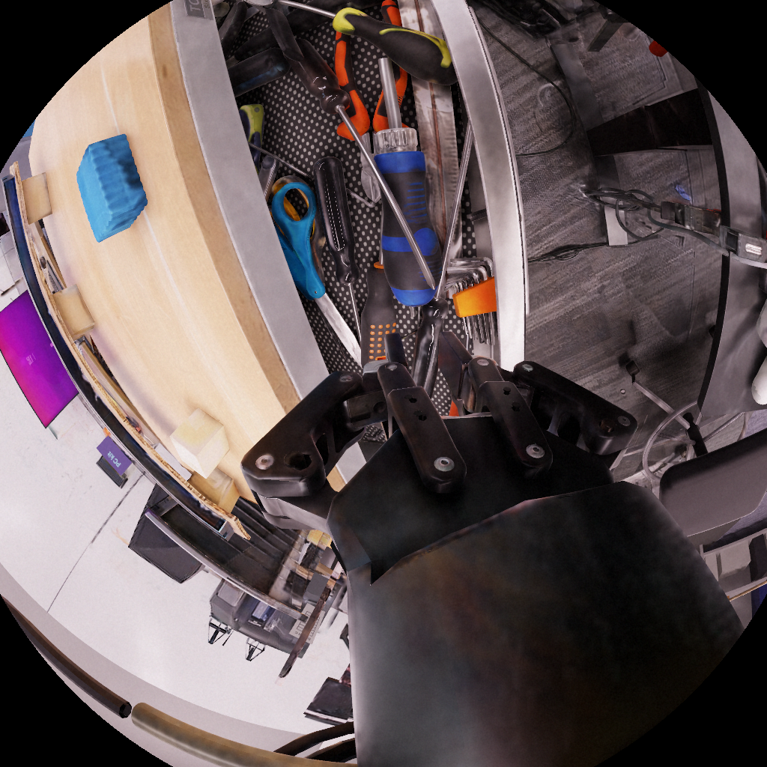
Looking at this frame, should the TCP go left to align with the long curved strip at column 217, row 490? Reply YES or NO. YES
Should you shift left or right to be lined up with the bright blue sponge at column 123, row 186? left
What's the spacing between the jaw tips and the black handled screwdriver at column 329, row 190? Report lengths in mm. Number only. 139
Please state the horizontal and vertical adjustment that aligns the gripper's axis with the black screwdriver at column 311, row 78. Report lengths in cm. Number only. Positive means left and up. [+6.2, +18.1]
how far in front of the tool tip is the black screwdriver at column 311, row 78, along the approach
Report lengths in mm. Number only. 62
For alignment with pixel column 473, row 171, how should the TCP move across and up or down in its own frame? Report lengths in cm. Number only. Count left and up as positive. [-4.7, +11.0]
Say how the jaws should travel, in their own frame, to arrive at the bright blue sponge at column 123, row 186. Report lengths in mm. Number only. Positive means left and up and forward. [+179, +118, +16]
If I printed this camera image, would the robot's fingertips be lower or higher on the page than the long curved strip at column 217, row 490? higher
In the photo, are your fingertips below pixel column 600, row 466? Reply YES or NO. NO
